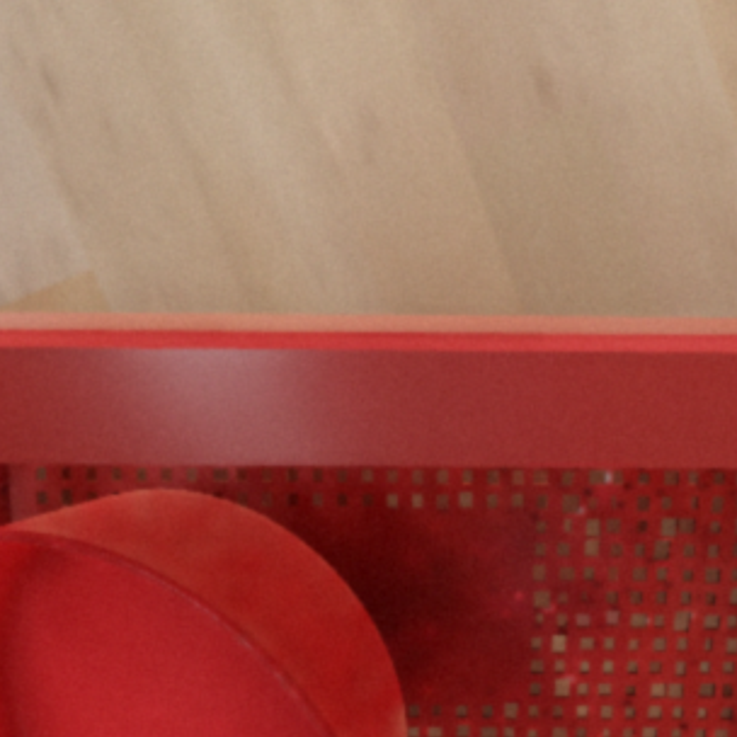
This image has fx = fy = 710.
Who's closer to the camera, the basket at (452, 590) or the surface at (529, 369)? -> the surface at (529, 369)
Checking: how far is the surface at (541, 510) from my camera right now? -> 199 mm
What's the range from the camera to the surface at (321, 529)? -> 203 mm
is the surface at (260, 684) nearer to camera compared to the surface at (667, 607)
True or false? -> true
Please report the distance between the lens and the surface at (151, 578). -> 110 mm
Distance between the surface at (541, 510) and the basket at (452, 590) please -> 34 mm
